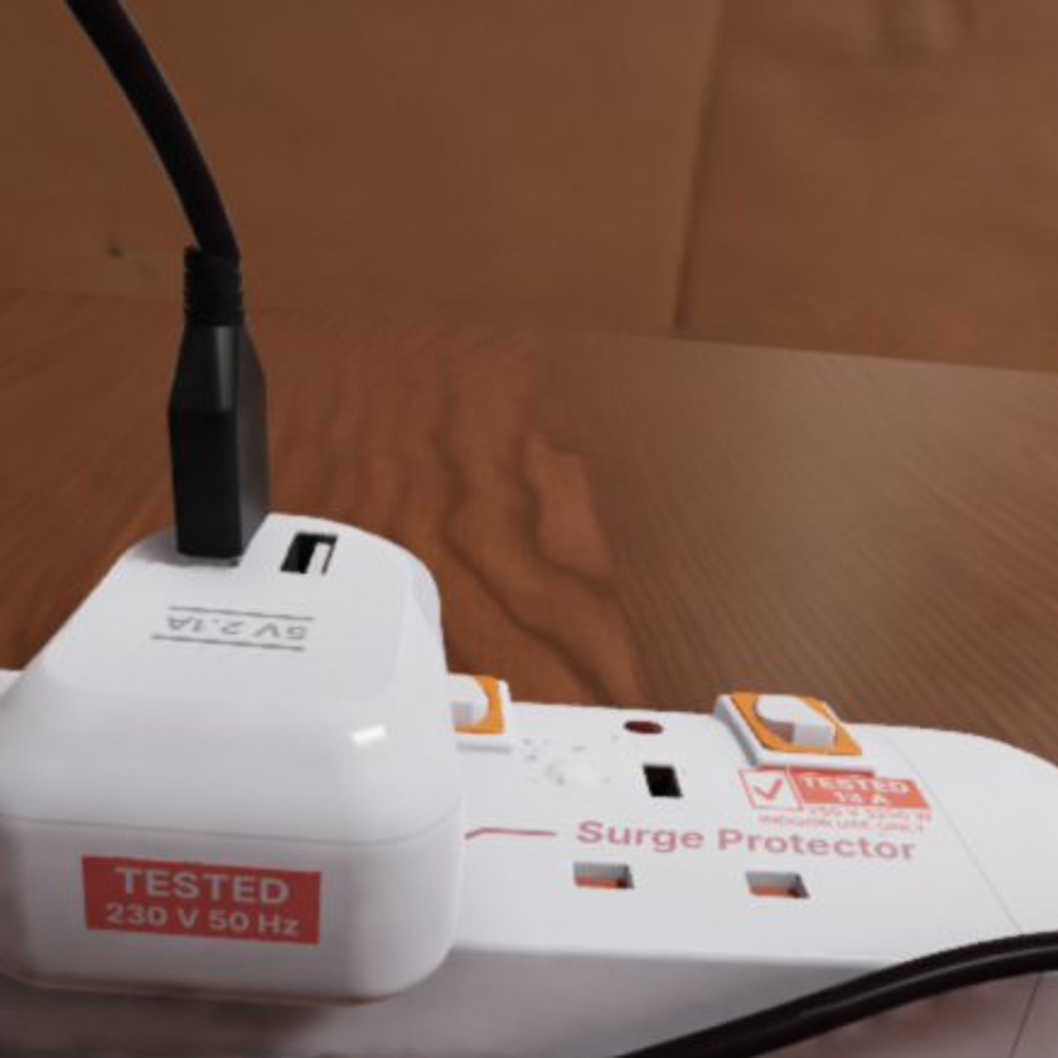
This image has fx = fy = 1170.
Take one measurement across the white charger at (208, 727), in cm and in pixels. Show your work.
True size ≈ 4.7 cm
Edges: (208, 566), (208, 996)
Apparent size = 996 - 566 = 430 px
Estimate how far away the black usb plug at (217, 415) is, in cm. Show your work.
True size ≈ 3.5 cm
Edges: (212, 254), (222, 566)
Apparent size = √((222 - 212)² + (566 - 254)²) = 312 px
Depth = focal length · true size / apparent size = 1170 · 3.5 / 312 = 13.1 cm
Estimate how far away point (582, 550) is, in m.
0.308
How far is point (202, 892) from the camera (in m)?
0.109
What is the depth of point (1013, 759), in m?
0.185
